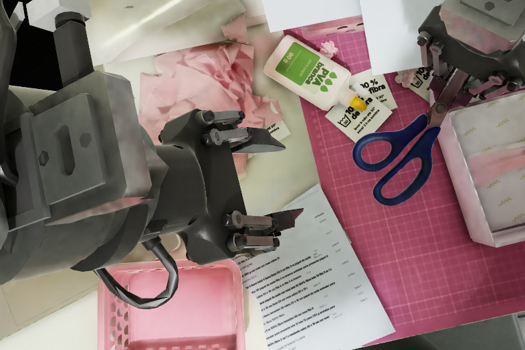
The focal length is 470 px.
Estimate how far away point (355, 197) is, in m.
0.58
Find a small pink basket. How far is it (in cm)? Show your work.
Pixel: (208, 287)
Endpoints: (97, 325), (243, 318)
Apparent size = √((243 - 97)² + (325 - 318)²) = 146 px
True size ≈ 16.0 cm
Distance = focal length · true size / apparent size = 470 · 16.0 / 146 = 51.5 cm
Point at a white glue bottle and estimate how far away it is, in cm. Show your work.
Pixel: (290, 71)
Endpoints: (273, 51), (352, 100)
Apparent size = √((352 - 273)² + (100 - 51)²) = 93 px
True size ≈ 11.6 cm
Distance = focal length · true size / apparent size = 470 · 11.6 / 93 = 58.6 cm
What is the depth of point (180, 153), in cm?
25.1
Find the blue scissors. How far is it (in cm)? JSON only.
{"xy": [434, 129], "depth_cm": 47.1}
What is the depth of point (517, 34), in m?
0.23
